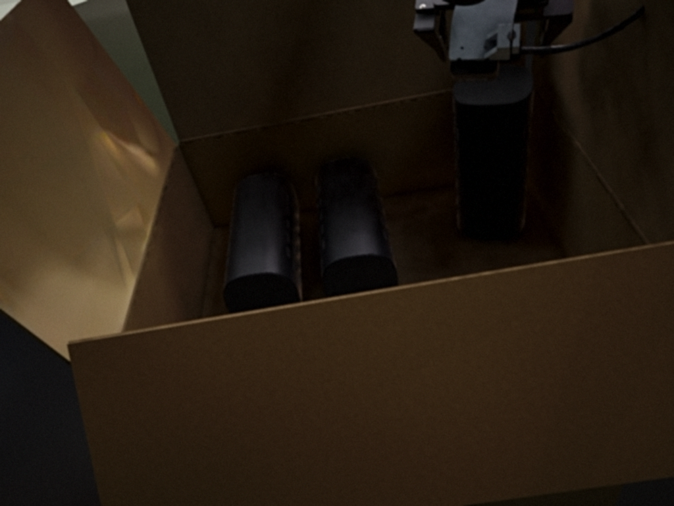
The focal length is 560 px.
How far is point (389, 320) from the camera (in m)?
0.410
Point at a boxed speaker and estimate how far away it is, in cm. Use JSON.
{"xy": [480, 190], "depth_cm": 69.7}
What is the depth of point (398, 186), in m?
0.849
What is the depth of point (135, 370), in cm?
42.4
